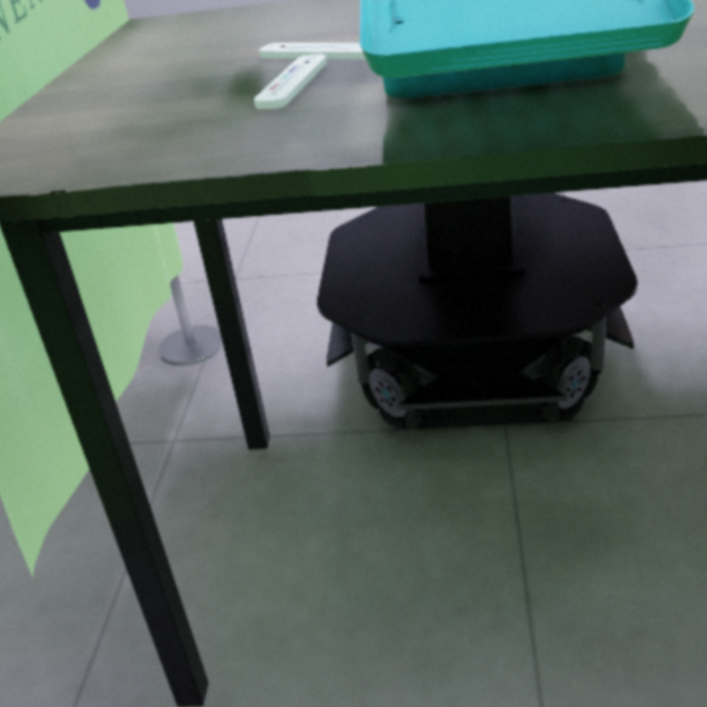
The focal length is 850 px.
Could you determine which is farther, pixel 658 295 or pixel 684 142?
pixel 658 295

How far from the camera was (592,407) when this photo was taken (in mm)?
1513

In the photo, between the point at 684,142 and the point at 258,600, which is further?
the point at 258,600

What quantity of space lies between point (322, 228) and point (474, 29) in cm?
166.1

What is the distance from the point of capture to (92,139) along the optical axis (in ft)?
2.48

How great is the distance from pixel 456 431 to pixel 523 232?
378 mm

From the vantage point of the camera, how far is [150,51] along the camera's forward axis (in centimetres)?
101.4

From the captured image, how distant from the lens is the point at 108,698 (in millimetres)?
1152

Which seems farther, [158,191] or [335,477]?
[335,477]

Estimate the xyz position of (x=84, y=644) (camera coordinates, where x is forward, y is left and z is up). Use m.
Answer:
(1.228, 0.380, -0.409)

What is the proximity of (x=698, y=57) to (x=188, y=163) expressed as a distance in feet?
1.48

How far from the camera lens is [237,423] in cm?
160.0

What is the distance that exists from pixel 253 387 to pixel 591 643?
0.66m

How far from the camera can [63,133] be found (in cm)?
78.2

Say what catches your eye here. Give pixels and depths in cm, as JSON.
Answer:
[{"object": "teal box", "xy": [472, 35], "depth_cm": 59.2}, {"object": "white thermometer", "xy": [288, 87], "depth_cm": 78.5}]

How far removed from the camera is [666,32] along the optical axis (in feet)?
1.77

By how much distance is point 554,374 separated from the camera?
1390 millimetres

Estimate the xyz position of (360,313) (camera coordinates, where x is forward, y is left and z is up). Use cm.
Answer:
(137.7, -1.1, 6.5)
